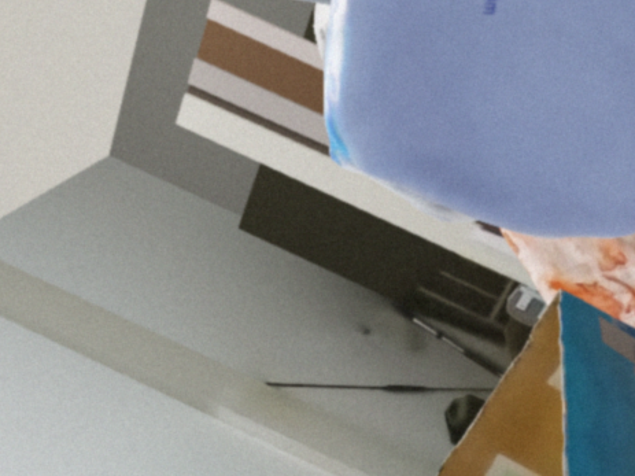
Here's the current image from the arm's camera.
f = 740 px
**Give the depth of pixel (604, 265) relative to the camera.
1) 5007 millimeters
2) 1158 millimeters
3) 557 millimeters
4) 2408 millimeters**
2)

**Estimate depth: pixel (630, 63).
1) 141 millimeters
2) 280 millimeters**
1)

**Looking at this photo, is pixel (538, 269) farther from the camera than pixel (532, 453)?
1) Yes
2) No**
1)

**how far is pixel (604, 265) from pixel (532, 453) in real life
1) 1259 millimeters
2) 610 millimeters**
2)

